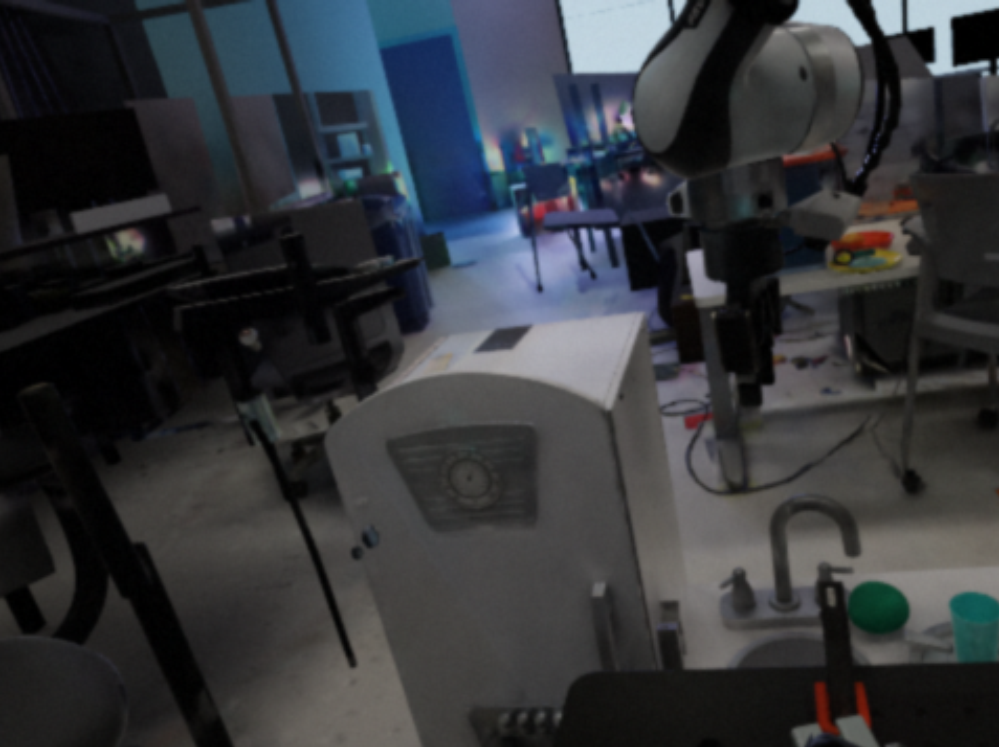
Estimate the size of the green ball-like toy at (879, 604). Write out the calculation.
Real size ≈ 5.7 cm
Opposite edges: (879, 581), (879, 634)
Apparent size = 634 − 581 = 53 px
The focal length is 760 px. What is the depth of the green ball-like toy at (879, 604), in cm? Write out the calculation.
Distance = focal length × real size / apparent size = 760 × 5.7 / 53 = 81.7 cm
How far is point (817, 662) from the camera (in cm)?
87.9
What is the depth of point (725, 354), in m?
0.691
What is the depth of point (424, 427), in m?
0.650
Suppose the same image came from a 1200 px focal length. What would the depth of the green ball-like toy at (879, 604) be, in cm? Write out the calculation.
Distance = focal length × real size / apparent size = 1200 × 5.7 / 53 = 129.1 cm
